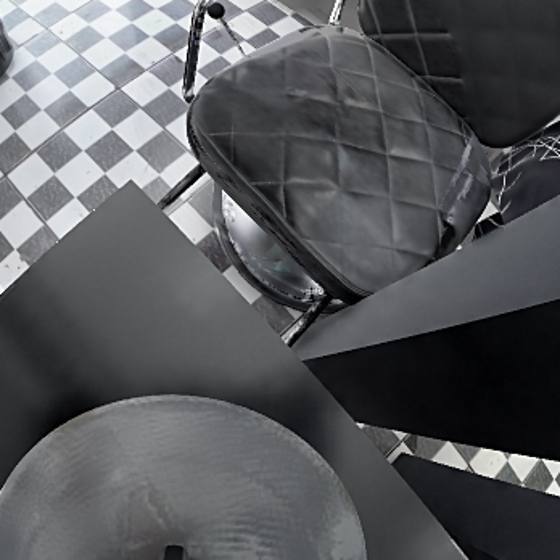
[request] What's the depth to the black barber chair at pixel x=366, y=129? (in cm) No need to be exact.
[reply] 76cm
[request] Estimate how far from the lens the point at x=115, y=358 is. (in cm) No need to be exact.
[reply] 12cm
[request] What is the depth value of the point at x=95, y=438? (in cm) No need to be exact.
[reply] 7cm
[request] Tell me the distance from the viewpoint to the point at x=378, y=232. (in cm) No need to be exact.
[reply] 72cm
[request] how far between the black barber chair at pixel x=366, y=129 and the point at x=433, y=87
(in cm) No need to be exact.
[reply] 23cm
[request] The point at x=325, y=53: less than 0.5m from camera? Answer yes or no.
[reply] No
